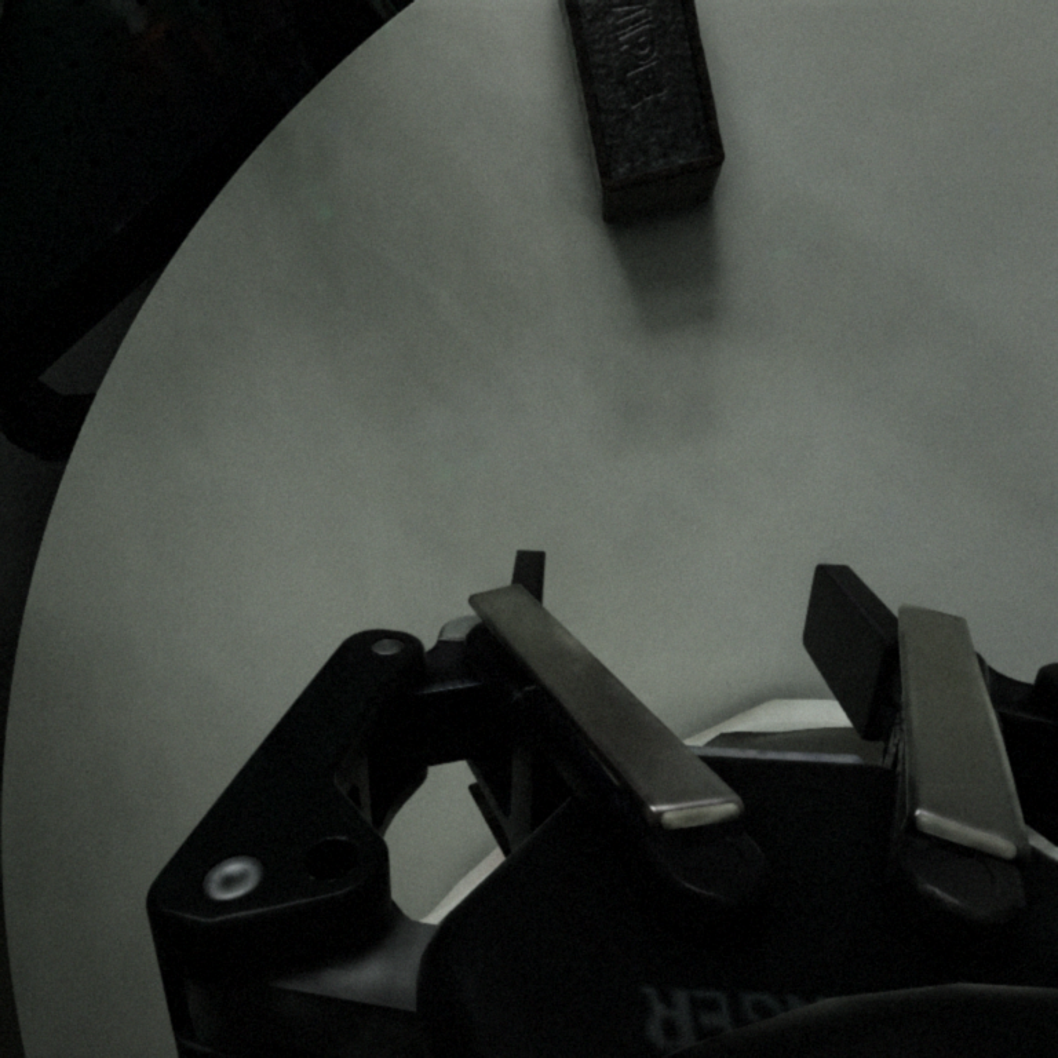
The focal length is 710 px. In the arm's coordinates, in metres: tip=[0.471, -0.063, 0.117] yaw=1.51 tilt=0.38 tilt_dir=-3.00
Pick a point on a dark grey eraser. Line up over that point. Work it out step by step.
Dark grey eraser: pixel (628, 65)
Spot straight below the gripper: (640, 563)
Error right in the picture ≈ -0.015 m
Error up in the picture ≈ 0.196 m
Picture right, in the arm's axes = (cos(yaw), sin(yaw)) = (cos(1.51), sin(1.51)) = (0.061, 0.998)
Picture up, in the arm's axes = (-sin(yaw), cos(yaw)) = (-0.998, 0.061)
Move = error right × picture right + error up × picture up = -0.015 × (0.061, 0.998) + 0.196 × (-0.998, 0.061) = (-0.197, -0.003) m
Goal = tip + move = (0.471, -0.063) + (-0.197, -0.003) = (0.274, -0.066) m
Length of the move = √((-0.197)² + (-0.003)²) = 0.197 m
Lined up to begin with (within 0.02 m)? 0.197 ≥ 0.02, so no
